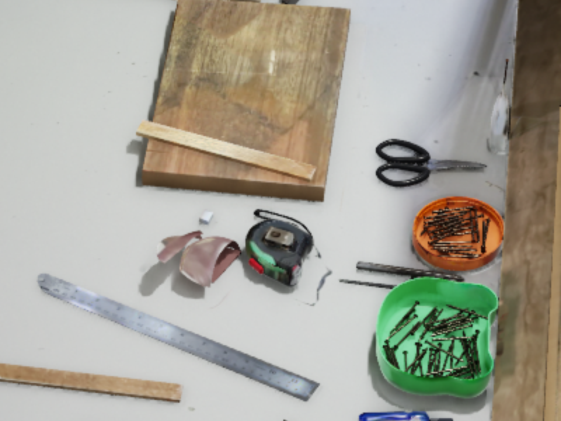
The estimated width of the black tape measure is 0.07 m.
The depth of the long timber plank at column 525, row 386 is 2.67 m.
